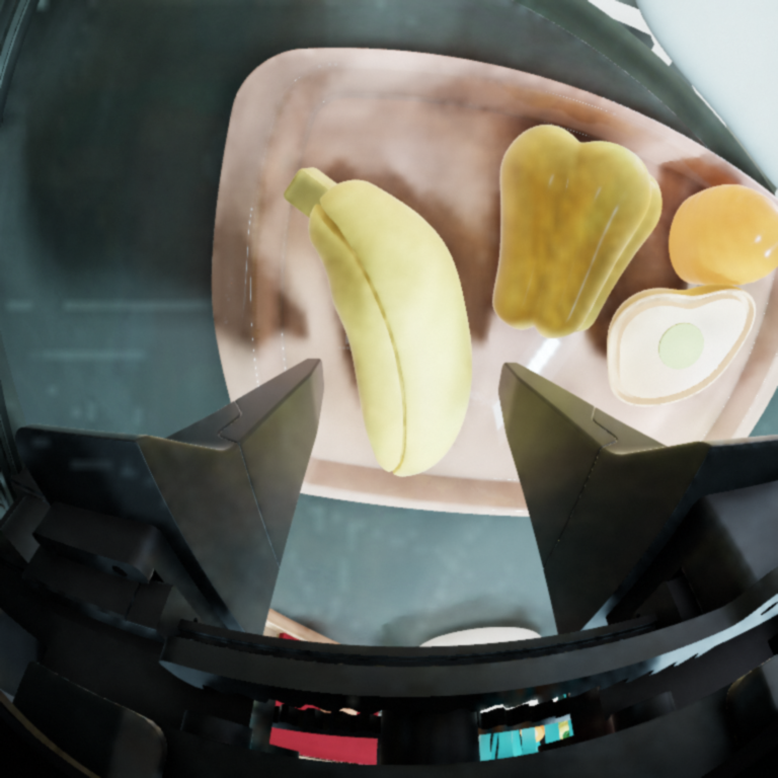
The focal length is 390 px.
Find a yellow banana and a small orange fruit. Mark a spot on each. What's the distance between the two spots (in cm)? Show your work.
Yellow banana: pixel (375, 244), depth ≈ 7.7 cm
Small orange fruit: pixel (717, 252), depth ≈ 7.5 cm
Difference across the image ≈ 9.5 cm
Depth difference = 7.7 - 7.5 = 0.2 cm
Straight-line distance = √(difference across the image² + depth difference²) = √(9.5² + 0.2²) = 9.5 cm
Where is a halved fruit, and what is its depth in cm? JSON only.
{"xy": [651, 359], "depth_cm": 9.9}
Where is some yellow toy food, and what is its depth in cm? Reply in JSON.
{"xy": [571, 262], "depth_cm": 8.4}
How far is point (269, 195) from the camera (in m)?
0.09
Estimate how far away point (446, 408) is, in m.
0.10
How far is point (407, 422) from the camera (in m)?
0.10
